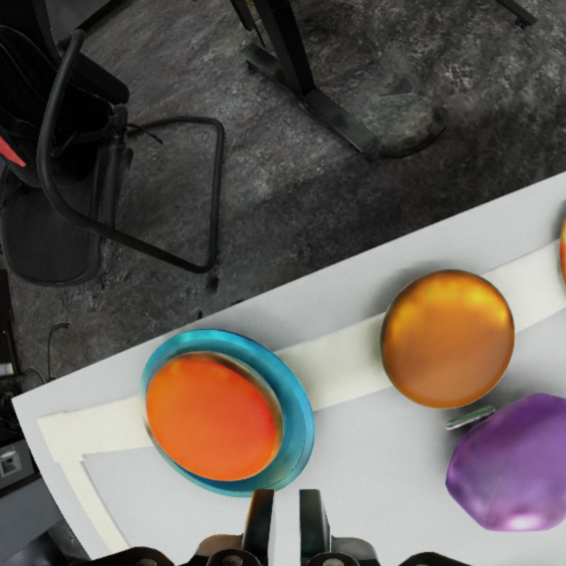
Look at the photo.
In the hand cam, gripper up or down to aim squarely at the toy patty?
Up.
Depth to the toy patty, please. In cm, please.
Approximately 12.8 cm.
In the wrist camera, up or down from the end effector centerline, how far is the purple toy at x=498, y=462 in cm?
Up by 0.7 cm.
Relative to the gripper, where exactly is point x=230, y=424: left/right, above/below, ahead/behind in cm?
Left by 2.7 cm, then up by 1.9 cm, then forward by 4.2 cm.
